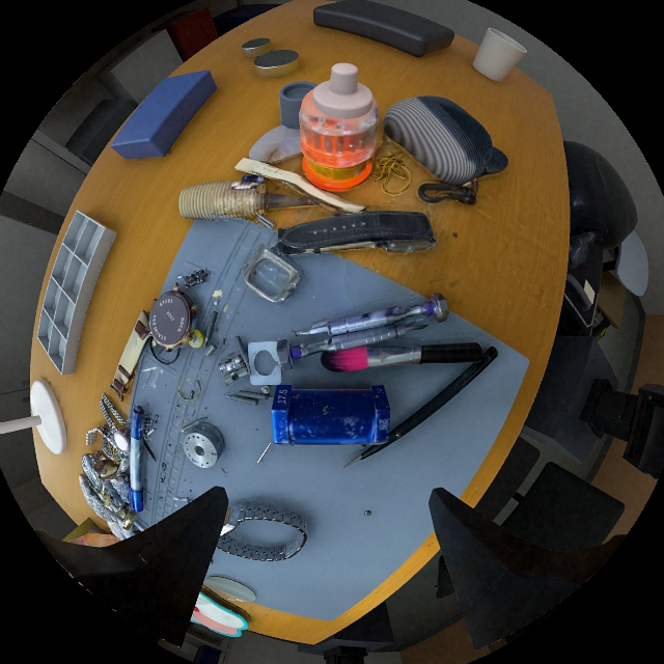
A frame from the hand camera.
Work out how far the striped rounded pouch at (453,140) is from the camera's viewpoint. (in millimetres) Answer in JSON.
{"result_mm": 139}
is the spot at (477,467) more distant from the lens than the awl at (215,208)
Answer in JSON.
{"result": true}
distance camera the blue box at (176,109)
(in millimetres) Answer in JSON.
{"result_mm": 143}
